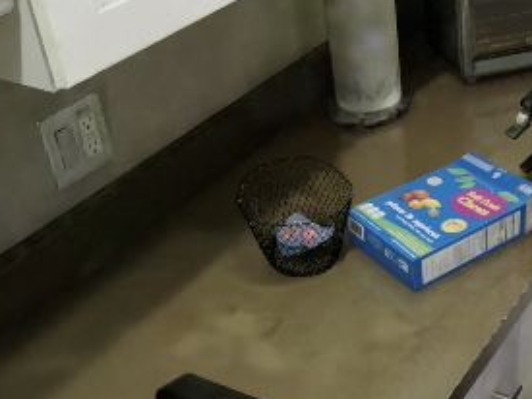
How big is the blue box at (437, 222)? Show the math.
Actual span ≈ 26.6 cm
Endpoints: (369, 257), (524, 180)
Span in pixels = sqrt((524 - 369)^2 + (257 - 180)^2) = 173 px
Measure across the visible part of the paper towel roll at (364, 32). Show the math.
Actual span ≈ 12.5 cm
Endpoints: (329, 36), (396, 29)
Span in pixels = sqrt((396 - 329)^2 + (36 - 29)^2) = 67 px
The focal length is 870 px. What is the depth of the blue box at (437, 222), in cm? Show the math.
Distance = focal length * actual span / span in pixels = 870 * 26.6 / 173 = 133.8 cm
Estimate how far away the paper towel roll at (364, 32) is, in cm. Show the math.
Distance = focal length * actual span / span in pixels = 870 * 12.5 / 67 = 162.3 cm
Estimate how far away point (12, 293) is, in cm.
123.5
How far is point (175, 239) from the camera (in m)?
1.41
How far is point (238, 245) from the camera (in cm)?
137.7
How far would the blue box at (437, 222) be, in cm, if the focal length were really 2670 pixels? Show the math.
Distance = focal length * actual span / span in pixels = 2670 * 26.6 / 173 = 410.5 cm
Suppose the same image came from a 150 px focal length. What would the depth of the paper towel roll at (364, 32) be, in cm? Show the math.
Distance = focal length * actual span / span in pixels = 150 * 12.5 / 67 = 28.0 cm
